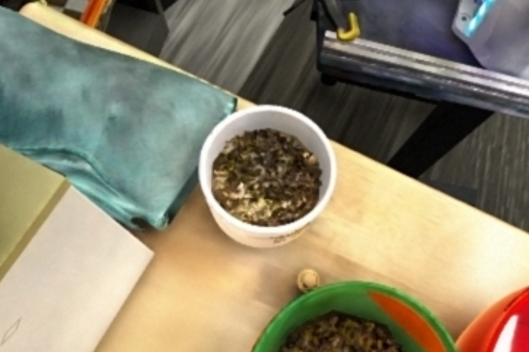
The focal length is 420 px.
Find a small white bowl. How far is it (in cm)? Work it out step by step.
Location: (276, 234)
Opposite edges: (217, 221), (315, 123)
Size in the image = √((315 - 217)² + (221 - 123)²) = 139 px
Physical size ≈ 8.5 cm
Depth = focal length × physical size / size in the image = 420 × 8.5 / 139 = 25.7 cm
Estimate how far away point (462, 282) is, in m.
0.307
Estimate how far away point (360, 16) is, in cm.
59.7
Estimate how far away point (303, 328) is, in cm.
25.8
